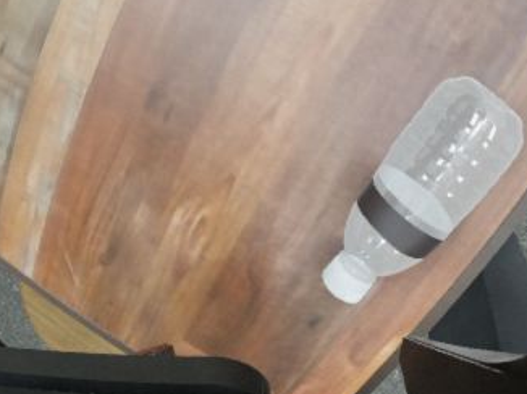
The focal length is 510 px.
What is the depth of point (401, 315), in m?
0.38
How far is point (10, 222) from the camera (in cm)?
43.1
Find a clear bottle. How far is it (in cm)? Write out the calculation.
Pixel: (396, 212)
Edge pixels: (386, 155), (463, 217)
Size in the image = sqrt((463 - 386)^2 + (217 - 155)^2) = 99 px
True size ≈ 6.0 cm
Depth = focal length * true size / size in the image = 510 * 6.0 / 99 = 30.9 cm
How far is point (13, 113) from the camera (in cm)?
38.8
